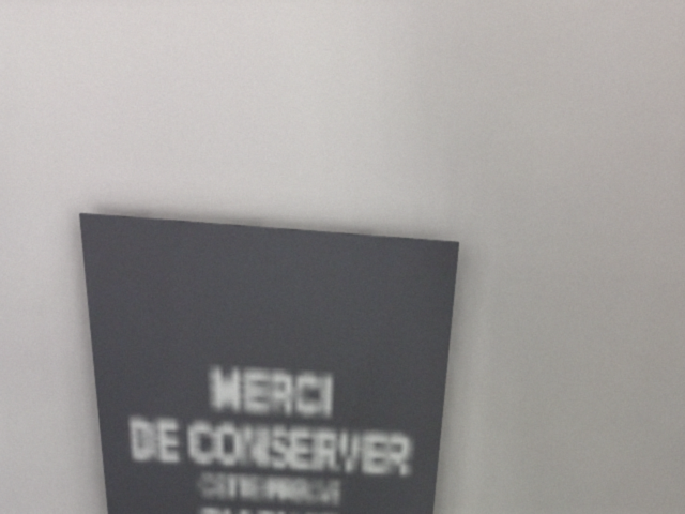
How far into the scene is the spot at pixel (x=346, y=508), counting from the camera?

~0.093 meters

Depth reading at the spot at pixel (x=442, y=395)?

~0.088 meters

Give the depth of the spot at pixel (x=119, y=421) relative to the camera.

~0.088 meters

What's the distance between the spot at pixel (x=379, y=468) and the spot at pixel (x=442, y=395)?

~0.012 meters

